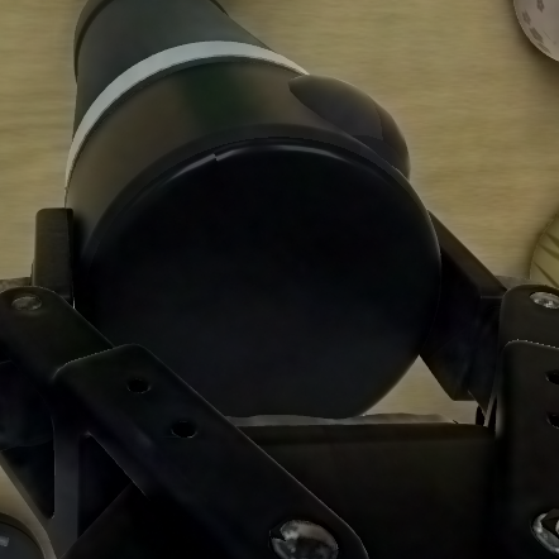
What is the distance between pixel [273, 42] and pixel [540, 316], measured point to point? Use centimetres. About 26.3 centimetres
What is the distance between pixel [550, 182] and pixel [486, 438], measured point to point? Use centimetres. About 35.2 centimetres
What is the distance between pixel [135, 534] and pixel [512, 57], measured point to point? Use centimetres. About 36.1 centimetres
Of pixel [135, 534] and pixel [512, 57], which has the smaller depth? Pixel [135, 534]
how far away is pixel [486, 438] from the camera in this shot
Use centimetres. About 10.5 centimetres
